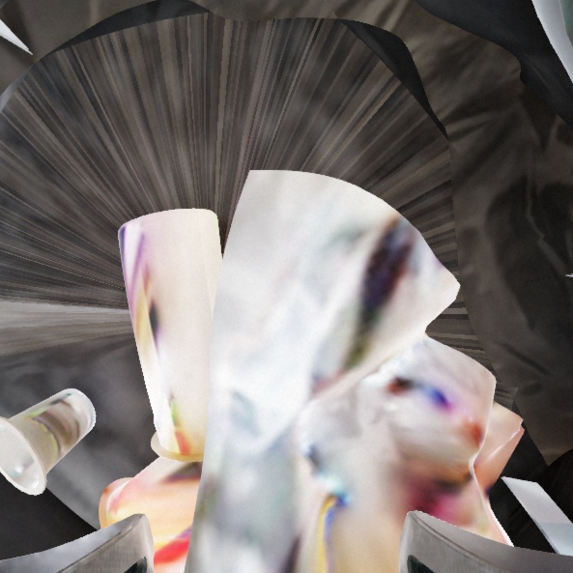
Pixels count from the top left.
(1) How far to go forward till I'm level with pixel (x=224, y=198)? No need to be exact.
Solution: 3 in
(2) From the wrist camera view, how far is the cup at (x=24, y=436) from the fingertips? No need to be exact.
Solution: 4 in
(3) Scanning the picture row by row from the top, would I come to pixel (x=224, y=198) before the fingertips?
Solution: yes
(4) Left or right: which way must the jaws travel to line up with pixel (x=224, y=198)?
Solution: left
